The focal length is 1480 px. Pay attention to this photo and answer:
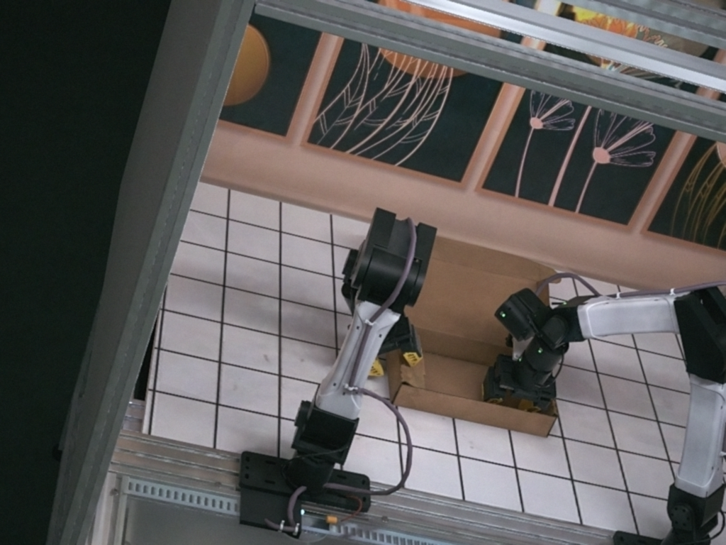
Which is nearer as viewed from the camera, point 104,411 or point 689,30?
point 689,30

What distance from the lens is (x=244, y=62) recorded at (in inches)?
105.10

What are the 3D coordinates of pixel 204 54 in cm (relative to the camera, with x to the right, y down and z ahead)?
(-15.0, -20.7, 140.2)

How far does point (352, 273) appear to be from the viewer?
2266mm

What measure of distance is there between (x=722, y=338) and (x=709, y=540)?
12.89 inches

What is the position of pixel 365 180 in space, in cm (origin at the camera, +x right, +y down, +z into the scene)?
(0.5, -17.6, 283.2)

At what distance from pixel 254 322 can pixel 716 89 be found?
1148 millimetres

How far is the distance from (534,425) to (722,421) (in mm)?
370

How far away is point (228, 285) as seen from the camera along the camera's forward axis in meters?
2.542

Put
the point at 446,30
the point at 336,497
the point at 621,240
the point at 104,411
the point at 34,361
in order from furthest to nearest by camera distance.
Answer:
the point at 34,361 > the point at 621,240 > the point at 336,497 > the point at 104,411 > the point at 446,30

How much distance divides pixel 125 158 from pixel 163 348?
6.167 feet

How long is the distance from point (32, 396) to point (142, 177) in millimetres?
1254

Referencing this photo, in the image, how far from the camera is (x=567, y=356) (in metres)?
2.700

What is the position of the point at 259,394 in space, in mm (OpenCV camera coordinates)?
(-165, 193, 2347)

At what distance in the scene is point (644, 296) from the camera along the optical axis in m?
2.242

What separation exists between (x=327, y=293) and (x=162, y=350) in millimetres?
376

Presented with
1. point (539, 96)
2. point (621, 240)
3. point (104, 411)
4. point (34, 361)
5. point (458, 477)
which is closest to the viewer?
point (104, 411)

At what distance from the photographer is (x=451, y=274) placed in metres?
2.630

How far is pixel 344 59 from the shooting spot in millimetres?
2674

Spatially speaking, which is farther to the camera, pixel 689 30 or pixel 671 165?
pixel 671 165

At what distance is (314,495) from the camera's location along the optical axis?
2.174 m

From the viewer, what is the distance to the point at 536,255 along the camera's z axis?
2.954m
